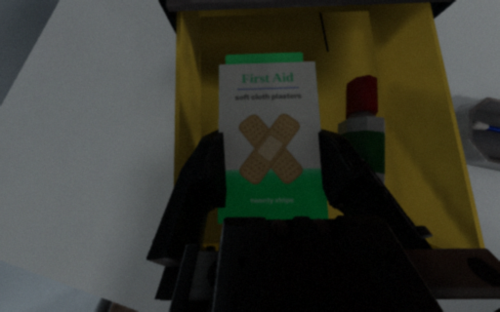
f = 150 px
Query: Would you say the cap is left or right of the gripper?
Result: Right.
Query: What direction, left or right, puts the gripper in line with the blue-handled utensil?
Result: Right.
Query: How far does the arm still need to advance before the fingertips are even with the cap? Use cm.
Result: About 4 cm.
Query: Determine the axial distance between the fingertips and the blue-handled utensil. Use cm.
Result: About 3 cm.
